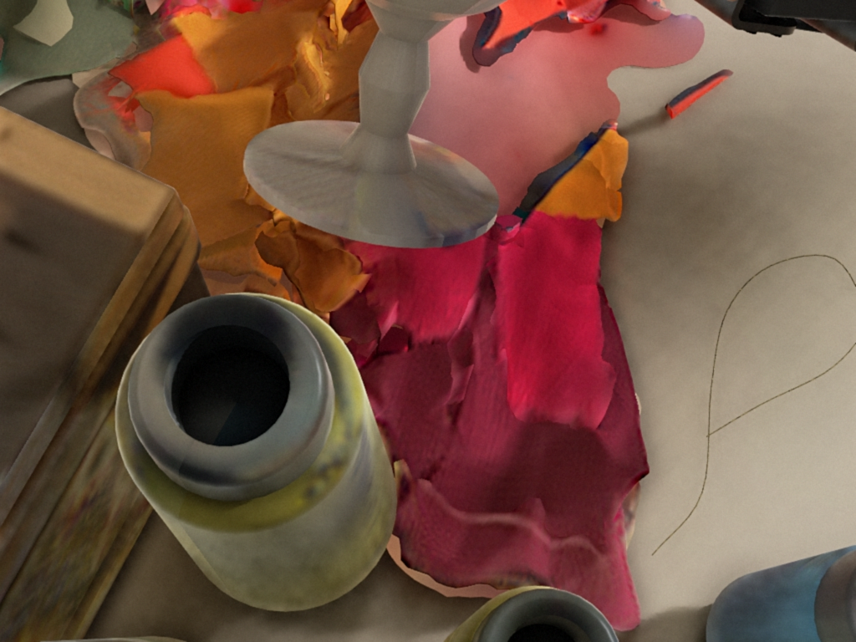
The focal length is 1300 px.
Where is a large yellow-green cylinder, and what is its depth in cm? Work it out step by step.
Location: (292, 501)
Opposite edges: (165, 524), (360, 376)
Size in the image = sqrt((360 - 165)^2 + (524 - 376)^2) = 245 px
True size ≈ 5.3 cm
Distance = focal length * true size / size in the image = 1300 * 5.3 / 245 = 28.1 cm
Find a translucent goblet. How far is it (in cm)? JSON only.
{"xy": [379, 185], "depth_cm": 31.6}
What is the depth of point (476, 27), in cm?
48.9
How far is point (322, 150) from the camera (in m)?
0.327
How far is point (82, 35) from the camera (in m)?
0.492
